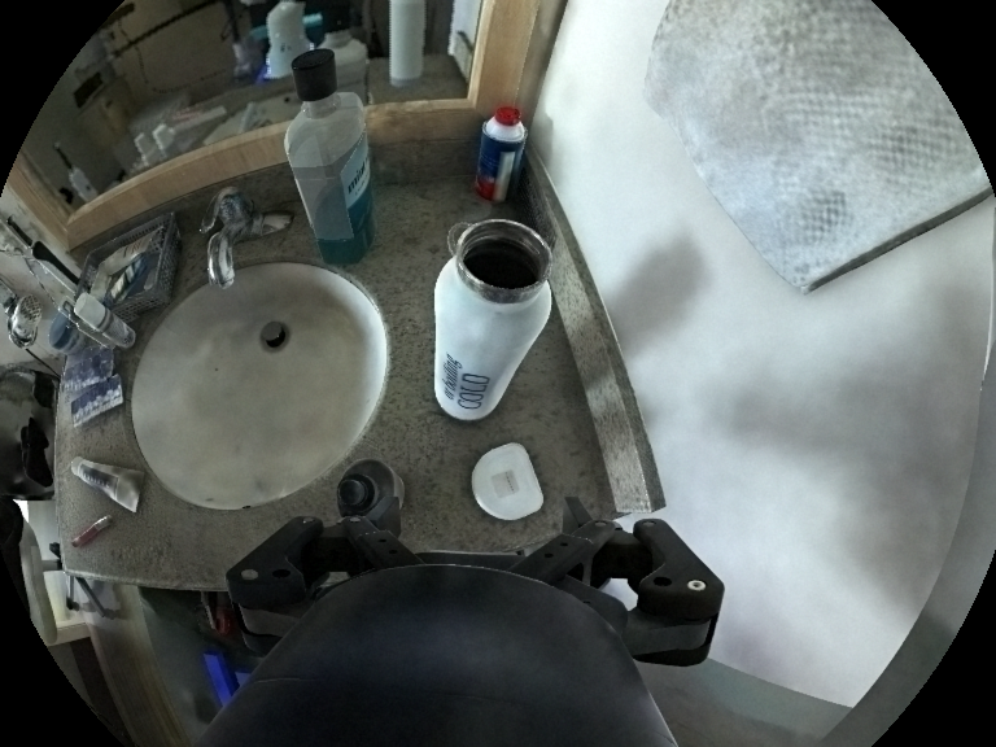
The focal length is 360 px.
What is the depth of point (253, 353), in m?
0.532
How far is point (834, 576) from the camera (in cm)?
13.6
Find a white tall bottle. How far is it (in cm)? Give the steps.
Location: (514, 270)
Edges: (435, 320), (546, 320)
Size in the image = 546 - 435 = 111 px
Real size ≈ 6.7 cm
Depth = focal length × real size / size in the image = 360 × 6.7 / 111 = 21.7 cm
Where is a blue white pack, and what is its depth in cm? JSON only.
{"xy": [90, 407], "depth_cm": 29.5}
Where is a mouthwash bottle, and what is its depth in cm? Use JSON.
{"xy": [323, 130], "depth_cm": 27.0}
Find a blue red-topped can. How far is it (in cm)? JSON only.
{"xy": [502, 160], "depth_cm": 44.6}
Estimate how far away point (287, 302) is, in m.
0.549
